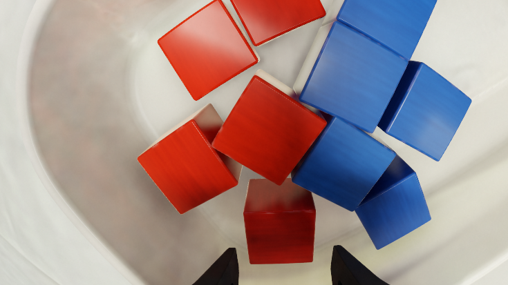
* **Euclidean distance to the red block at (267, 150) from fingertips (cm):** 4.6
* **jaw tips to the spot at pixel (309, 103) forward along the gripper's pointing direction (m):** 0.011
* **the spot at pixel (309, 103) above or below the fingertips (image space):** above
